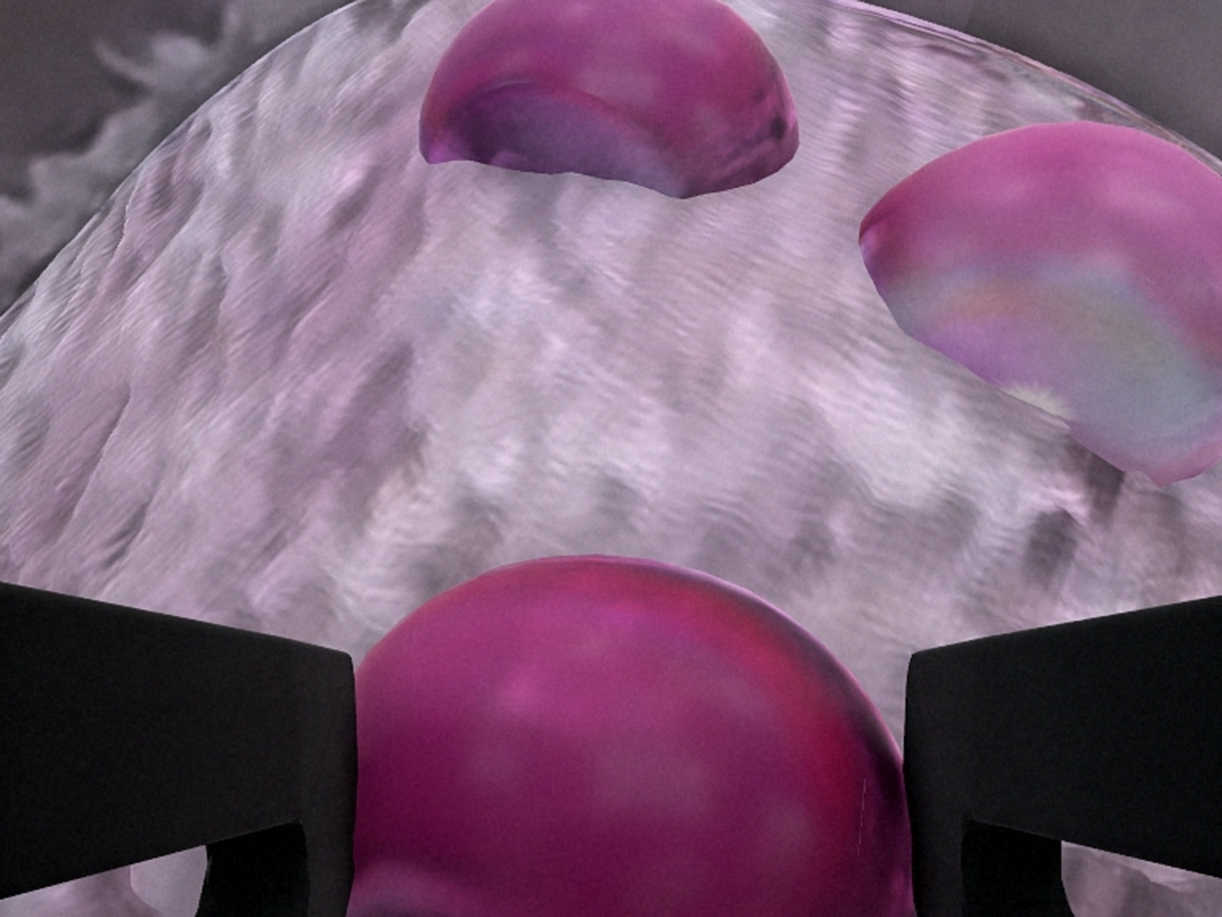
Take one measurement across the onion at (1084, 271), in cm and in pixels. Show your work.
Physical span: about 3.3 cm
Edge pixels: (1007, 393), (1167, 142)
Span in the image = sqrt((1167 - 1007)^2 + (393 - 142)^2) = 298 px
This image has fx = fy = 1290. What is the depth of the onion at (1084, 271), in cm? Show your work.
Depth = focal length * physical span / span in the image = 1290 * 3.3 / 298 = 14.3 cm
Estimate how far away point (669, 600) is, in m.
0.087
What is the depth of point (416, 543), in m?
0.119
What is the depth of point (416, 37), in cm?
20.2
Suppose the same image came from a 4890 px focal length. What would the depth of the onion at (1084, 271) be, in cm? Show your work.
Depth = focal length * physical span / span in the image = 4890 * 3.3 / 298 = 54.2 cm
